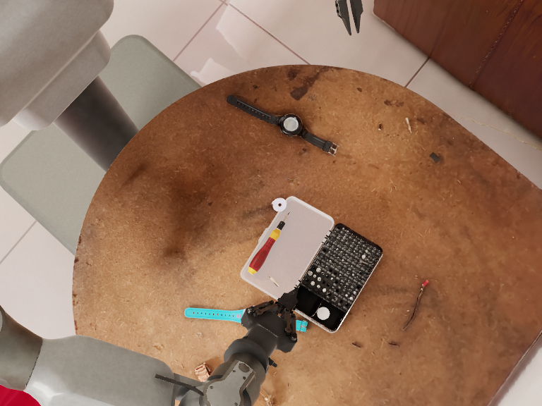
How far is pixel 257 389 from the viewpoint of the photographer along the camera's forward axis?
1155 millimetres

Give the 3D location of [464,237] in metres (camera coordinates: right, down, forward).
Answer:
(0.329, 0.060, 1.403)

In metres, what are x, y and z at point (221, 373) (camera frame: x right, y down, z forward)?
(-0.069, 0.237, 1.143)

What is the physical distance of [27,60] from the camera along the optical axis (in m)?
1.18

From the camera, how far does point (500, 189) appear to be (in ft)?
4.64

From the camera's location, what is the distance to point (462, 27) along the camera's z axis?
2167 mm

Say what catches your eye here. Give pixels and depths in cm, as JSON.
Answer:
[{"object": "turquoise digital watch", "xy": [188, 313], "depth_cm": 139.3}, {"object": "black watch", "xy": [296, 126], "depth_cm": 143.2}]

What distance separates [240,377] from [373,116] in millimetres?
561

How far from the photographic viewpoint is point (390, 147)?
4.717 feet

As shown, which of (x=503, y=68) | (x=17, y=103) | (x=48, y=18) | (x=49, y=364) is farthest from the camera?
(x=503, y=68)

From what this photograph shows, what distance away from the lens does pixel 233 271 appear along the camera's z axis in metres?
1.41

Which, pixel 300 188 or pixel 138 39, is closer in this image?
pixel 300 188

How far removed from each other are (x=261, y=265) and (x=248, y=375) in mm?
299

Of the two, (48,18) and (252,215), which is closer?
(48,18)

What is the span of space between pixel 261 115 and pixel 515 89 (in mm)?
1071

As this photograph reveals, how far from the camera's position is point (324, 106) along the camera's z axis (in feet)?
4.78

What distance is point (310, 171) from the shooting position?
1.44 m

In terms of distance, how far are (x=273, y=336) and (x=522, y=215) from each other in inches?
19.39
